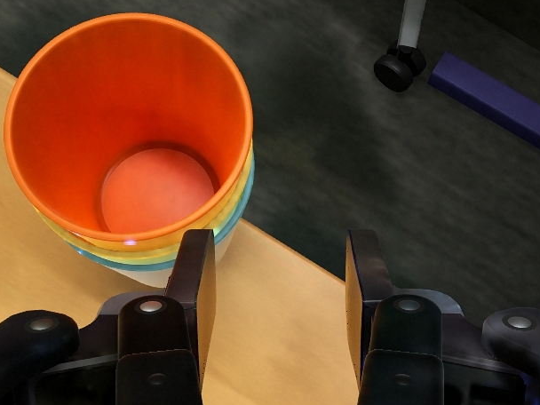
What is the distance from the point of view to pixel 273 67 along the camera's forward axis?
1.216 m

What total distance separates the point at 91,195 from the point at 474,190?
922mm

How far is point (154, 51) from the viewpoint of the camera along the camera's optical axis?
274 millimetres

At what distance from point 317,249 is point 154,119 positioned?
0.829 m

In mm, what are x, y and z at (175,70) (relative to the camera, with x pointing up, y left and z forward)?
(47, 34, 282)

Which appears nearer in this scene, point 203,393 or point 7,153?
point 7,153

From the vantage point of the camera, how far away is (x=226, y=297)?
1.162ft

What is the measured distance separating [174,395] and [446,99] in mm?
1147

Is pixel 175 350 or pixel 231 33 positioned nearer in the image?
pixel 175 350

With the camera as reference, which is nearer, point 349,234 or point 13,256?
point 349,234

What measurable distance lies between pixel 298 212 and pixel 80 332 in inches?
39.56

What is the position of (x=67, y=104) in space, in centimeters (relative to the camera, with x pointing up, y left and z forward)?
(3.5, 7.1, 28.0)

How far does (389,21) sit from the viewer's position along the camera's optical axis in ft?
4.081

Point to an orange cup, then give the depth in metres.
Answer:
(138, 163), 0.329 metres

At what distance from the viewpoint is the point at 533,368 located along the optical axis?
12.7 centimetres

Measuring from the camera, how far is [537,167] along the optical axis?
1176 millimetres

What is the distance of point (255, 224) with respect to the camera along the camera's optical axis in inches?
44.88

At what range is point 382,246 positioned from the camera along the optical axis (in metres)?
1.134
